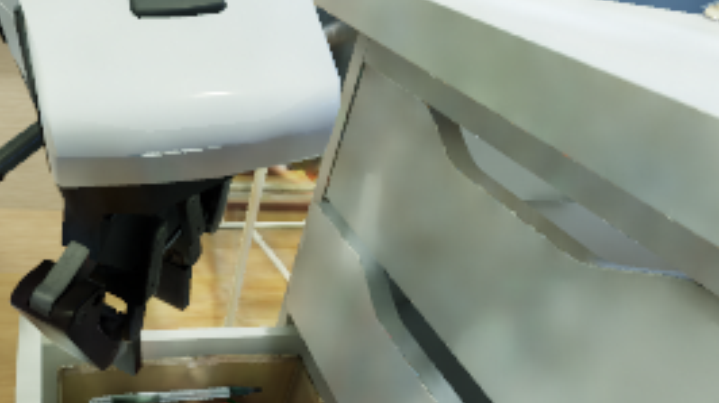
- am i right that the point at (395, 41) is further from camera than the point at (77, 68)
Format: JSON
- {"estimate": true}
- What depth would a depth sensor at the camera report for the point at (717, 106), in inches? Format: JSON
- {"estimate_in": 8.6}
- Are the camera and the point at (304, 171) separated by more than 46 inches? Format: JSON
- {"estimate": true}
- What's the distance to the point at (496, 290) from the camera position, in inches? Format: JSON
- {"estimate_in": 11.7}
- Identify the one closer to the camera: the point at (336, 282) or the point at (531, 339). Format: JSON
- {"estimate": "point at (531, 339)"}
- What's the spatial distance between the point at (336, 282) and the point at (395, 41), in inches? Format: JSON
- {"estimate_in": 6.4}
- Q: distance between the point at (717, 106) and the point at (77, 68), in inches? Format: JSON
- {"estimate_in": 7.6}
